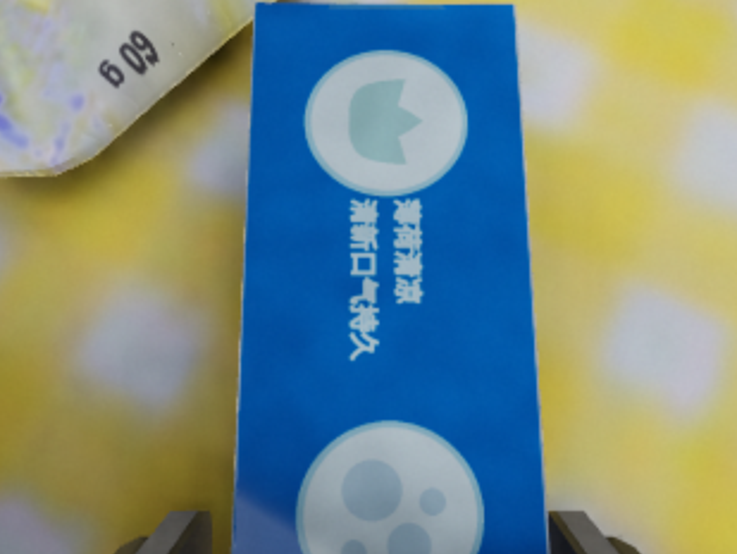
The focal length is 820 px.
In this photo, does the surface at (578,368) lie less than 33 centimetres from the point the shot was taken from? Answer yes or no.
yes
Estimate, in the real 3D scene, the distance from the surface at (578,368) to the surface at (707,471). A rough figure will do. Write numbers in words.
four centimetres
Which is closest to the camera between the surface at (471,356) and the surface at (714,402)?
the surface at (471,356)
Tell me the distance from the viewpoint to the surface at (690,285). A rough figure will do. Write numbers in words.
nineteen centimetres
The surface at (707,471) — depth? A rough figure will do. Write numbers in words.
eighteen centimetres
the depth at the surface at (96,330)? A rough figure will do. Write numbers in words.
nineteen centimetres
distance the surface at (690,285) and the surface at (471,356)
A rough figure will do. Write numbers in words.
eight centimetres
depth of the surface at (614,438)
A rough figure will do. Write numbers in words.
eighteen centimetres
